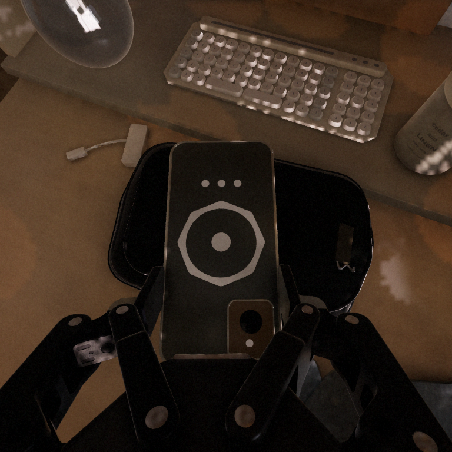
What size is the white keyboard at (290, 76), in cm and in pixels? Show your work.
Actual size ≈ 27.9 cm
Opposite edges: (180, 43), (385, 106)
Apparent size = √((385 − 180)² + (106 − 43)²) = 214 px
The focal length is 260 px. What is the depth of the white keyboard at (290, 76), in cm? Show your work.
Distance = focal length × actual size ÷ apparent size = 260 × 27.9 ÷ 214 = 33.9 cm
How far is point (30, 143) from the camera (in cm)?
34.4
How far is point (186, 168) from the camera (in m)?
0.18
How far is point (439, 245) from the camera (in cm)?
29.1
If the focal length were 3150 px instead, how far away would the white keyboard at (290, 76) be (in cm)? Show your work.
Distance = focal length × actual size ÷ apparent size = 3150 × 27.9 ÷ 214 = 410.7 cm
